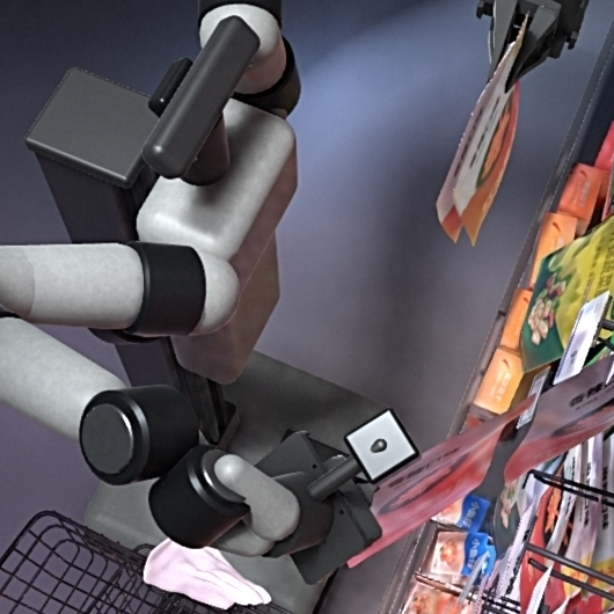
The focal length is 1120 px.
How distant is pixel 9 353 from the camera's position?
2.614 feet

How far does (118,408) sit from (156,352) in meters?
0.913

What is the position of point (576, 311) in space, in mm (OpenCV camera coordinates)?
(443, 7, 1840)

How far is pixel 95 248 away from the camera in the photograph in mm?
1030

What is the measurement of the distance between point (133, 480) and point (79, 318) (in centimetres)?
31.3

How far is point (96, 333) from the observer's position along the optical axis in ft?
3.983

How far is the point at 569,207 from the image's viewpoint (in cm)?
224.2

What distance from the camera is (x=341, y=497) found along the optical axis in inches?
32.30

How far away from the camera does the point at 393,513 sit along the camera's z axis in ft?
3.347

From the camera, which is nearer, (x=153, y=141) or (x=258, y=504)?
(x=258, y=504)

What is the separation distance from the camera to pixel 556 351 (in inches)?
74.58

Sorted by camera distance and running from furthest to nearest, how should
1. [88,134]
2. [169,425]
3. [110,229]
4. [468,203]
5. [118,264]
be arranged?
[110,229] → [88,134] → [468,203] → [118,264] → [169,425]

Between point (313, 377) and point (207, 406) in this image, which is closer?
point (207, 406)

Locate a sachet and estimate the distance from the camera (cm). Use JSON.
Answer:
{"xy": [460, 548], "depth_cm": 200.7}

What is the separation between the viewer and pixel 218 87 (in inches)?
43.05

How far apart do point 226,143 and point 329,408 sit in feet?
3.553

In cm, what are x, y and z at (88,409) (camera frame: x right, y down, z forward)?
(-14.6, 6.9, 75.0)

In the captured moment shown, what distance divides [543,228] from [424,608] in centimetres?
78.0
